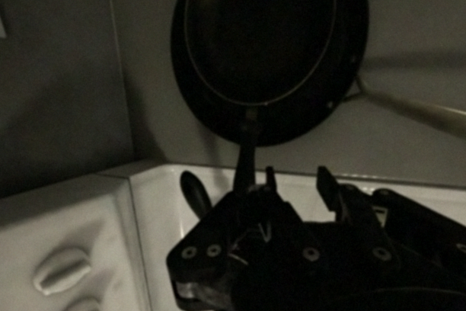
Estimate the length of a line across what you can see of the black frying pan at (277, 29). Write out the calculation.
Physical span ≈ 16.9 cm
Edges: (194, 66), (315, 66)
Apparent span = 315 - 194 = 121 px
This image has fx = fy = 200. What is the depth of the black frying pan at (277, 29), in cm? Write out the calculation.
Distance from the camera = focal length * physical span / apparent span = 200 * 16.9 / 121 = 27.9 cm
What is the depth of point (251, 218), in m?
0.12
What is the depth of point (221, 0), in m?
0.29
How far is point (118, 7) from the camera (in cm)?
36.3
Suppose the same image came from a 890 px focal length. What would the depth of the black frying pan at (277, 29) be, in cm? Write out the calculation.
Distance from the camera = focal length * physical span / apparent span = 890 * 16.9 / 121 = 124.3 cm
